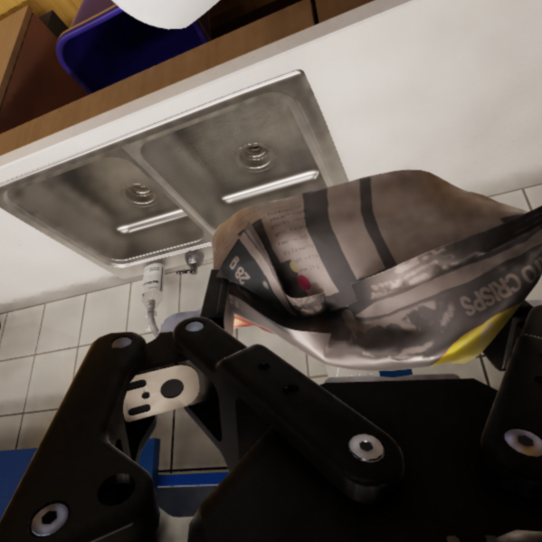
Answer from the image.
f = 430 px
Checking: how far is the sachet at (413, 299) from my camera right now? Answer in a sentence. The distance between the lens and the sachet at (413, 299) is 12.5 cm.
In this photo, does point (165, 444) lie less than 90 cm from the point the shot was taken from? no
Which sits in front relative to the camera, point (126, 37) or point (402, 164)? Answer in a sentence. Checking point (126, 37) against point (402, 164), the one with less depth is point (402, 164).
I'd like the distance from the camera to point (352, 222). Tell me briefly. The camera's distance to point (352, 222) comes out to 13.6 cm.
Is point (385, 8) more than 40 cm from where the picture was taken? yes
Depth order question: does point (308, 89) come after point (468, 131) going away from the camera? no
